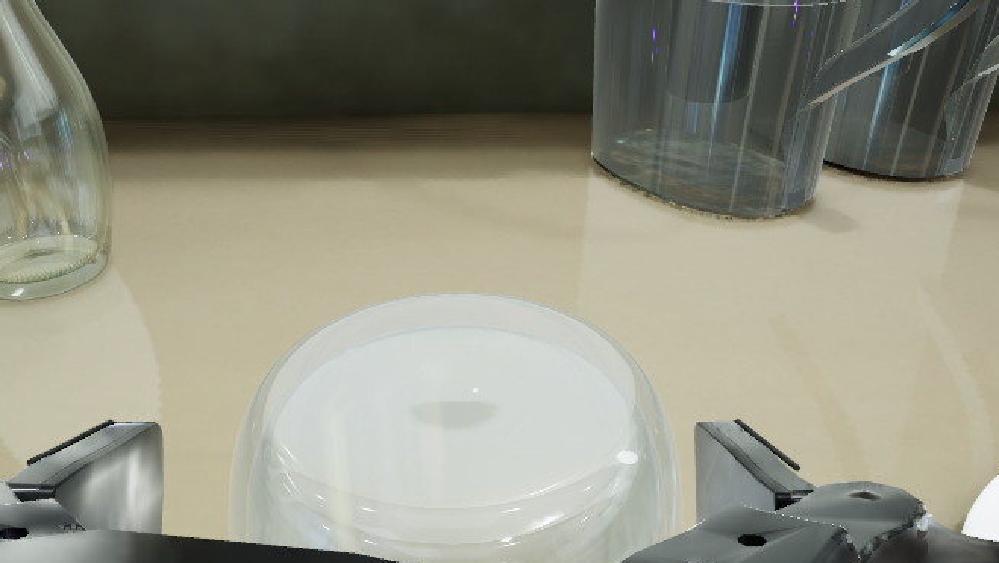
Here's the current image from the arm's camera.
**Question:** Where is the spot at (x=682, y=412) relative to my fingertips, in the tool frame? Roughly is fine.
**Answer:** The gripper should go 0.09 metres right, 0.03 metres down and 0.17 metres forward.

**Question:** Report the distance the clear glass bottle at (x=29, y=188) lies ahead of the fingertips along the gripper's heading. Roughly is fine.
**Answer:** 0.22 metres from the fingertips.

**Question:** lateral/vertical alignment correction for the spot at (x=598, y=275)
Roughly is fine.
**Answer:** Translate 0.07 metres right and 0.01 metres up.

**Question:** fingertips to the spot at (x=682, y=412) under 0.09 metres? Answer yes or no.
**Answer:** No.

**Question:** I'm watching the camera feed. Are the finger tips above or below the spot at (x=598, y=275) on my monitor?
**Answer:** In the picture, the finger tips are below the spot at (x=598, y=275).

